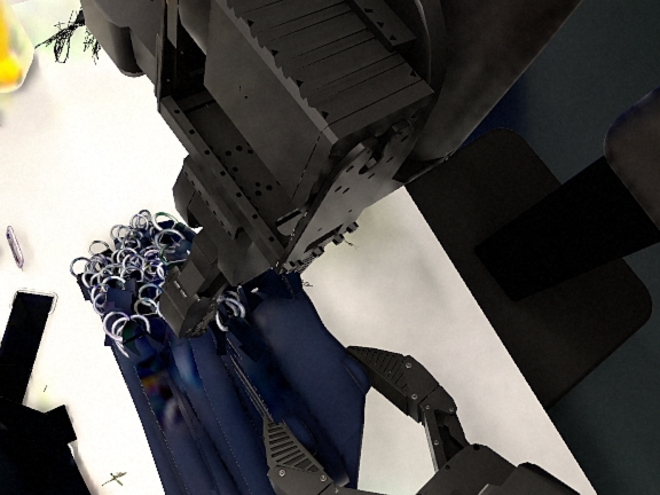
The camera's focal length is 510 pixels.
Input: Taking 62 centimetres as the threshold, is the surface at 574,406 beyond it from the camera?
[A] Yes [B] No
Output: A
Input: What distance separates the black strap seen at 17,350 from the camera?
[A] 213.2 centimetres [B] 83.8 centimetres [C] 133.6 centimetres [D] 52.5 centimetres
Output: D
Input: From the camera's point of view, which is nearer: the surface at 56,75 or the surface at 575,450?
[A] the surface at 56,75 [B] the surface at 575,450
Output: A
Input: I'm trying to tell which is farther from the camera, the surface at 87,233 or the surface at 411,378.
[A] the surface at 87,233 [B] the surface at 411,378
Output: A
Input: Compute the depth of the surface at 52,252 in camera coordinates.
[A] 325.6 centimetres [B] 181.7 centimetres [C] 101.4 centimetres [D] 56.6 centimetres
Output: D
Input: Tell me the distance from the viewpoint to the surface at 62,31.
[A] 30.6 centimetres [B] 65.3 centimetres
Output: B
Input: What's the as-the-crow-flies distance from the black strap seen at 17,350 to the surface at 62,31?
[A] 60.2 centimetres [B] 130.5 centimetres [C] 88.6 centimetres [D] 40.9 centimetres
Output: D
